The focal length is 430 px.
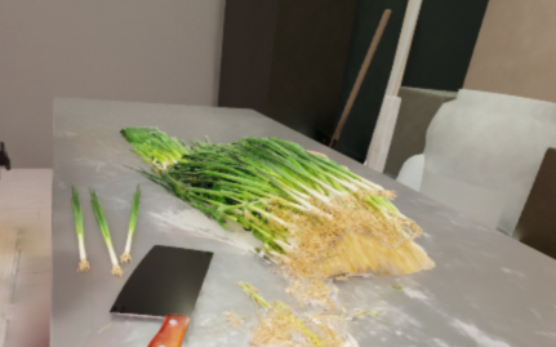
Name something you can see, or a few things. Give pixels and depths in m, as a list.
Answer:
- cleaver (169, 279): 0.504 m

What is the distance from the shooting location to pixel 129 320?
0.42 meters

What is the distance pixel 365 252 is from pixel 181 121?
1.02 metres

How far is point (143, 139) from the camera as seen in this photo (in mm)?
1107

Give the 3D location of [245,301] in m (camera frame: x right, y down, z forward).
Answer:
(-0.041, 0.157, 0.491)

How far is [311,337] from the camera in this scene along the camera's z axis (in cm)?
43.3

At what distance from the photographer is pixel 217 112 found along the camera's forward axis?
1750mm

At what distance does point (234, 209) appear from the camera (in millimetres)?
678

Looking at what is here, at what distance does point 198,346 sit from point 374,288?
26.7cm

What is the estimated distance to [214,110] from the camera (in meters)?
1.80

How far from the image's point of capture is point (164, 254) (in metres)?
0.57

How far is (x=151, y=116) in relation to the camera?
149.6 centimetres

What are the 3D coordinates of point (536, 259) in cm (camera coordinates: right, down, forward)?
(43.9, 15.7, 74.1)
